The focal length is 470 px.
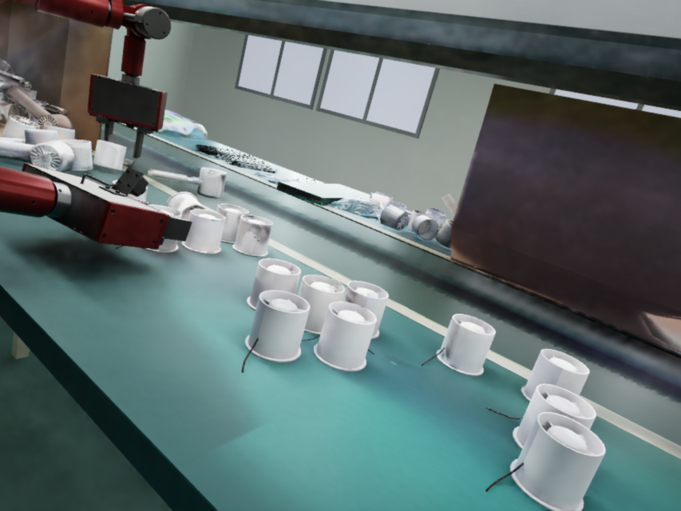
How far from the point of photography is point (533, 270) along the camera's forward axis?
3.244 ft

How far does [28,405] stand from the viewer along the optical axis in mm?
1299

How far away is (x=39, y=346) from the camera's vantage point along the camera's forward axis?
395 millimetres

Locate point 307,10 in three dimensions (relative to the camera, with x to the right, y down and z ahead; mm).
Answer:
(-72, -536, 1024)

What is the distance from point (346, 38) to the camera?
3.731 feet

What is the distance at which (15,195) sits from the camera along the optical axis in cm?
44.1

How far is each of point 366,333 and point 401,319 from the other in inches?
7.40

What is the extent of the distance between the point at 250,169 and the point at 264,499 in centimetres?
139.5

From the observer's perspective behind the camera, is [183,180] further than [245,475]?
Yes

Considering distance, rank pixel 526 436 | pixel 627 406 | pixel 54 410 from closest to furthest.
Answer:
1. pixel 526 436
2. pixel 627 406
3. pixel 54 410

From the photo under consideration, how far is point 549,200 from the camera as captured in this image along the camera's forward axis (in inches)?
37.81

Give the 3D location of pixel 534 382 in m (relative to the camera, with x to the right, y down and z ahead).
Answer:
(0.209, 0.137, 0.505)

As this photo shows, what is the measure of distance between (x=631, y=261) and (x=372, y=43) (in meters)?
0.728

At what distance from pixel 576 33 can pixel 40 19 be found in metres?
1.346

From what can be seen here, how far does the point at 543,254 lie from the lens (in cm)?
97.5

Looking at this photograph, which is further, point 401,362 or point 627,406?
point 627,406

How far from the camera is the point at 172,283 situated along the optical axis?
54.7 cm
